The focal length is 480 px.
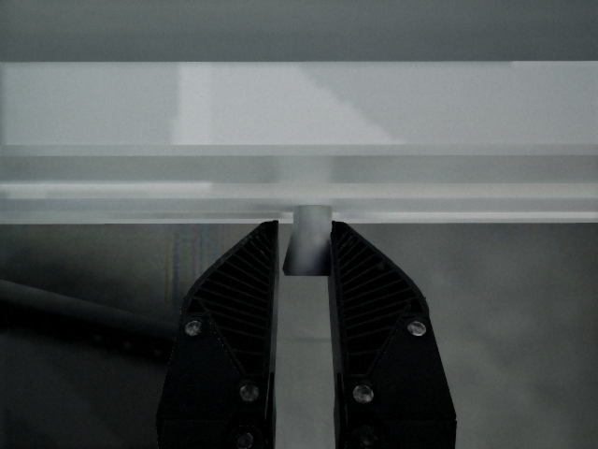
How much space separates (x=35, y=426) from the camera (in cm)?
54.8

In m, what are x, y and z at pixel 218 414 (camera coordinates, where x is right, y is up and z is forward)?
(-0.018, -0.041, 0.105)

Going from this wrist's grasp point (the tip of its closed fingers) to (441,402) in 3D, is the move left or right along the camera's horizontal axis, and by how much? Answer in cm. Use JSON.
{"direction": "right", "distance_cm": 2.4}

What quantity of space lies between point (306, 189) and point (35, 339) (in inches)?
21.41

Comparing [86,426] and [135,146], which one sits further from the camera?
[86,426]

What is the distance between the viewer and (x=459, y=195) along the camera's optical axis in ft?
0.442

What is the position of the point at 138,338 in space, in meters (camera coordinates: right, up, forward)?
(-0.192, -0.136, 0.578)

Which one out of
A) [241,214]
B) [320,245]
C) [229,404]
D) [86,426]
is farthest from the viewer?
[86,426]

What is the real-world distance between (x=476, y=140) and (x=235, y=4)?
0.163 meters

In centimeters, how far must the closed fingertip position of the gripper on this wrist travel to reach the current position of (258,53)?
9.4

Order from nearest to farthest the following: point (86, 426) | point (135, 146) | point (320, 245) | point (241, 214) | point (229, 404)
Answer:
point (135, 146) < point (229, 404) < point (320, 245) < point (241, 214) < point (86, 426)

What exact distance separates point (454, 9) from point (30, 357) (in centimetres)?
56.6

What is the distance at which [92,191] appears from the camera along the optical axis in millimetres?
133

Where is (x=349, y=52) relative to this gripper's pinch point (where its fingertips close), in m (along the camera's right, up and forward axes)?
(0.015, 0.082, 0.041)

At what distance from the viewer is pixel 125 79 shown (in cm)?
8.0

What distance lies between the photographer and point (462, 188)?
0.432 ft

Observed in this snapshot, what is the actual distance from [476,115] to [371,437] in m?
0.067

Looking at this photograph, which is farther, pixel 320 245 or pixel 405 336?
pixel 320 245

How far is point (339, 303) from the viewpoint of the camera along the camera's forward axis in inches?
5.12

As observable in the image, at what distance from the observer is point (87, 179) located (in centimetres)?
10.3

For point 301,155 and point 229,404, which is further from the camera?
point 229,404

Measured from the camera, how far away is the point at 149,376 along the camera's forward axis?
0.552 m

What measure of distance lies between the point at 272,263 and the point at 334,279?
0.019 metres

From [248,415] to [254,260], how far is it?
0.165ft

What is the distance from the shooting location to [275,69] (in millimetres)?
80

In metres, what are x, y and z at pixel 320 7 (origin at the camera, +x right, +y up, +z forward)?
(0.009, 0.094, 0.209)

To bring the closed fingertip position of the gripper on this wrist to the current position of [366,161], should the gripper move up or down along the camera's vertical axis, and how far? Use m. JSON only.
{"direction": "up", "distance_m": 0.019}
